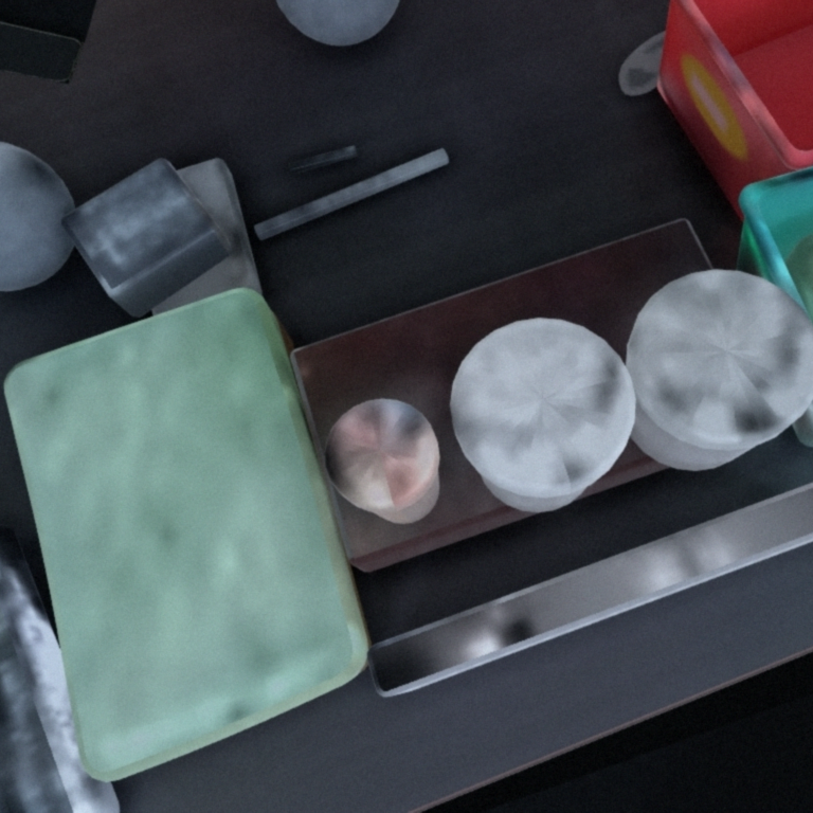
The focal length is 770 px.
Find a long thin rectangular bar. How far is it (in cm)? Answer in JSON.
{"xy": [538, 611], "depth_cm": 21.7}
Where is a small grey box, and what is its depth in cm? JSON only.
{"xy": [137, 247], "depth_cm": 28.4}
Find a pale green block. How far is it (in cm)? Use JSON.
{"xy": [166, 571], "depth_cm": 23.6}
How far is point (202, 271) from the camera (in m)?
0.298
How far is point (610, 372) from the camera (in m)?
0.201
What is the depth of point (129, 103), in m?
0.346
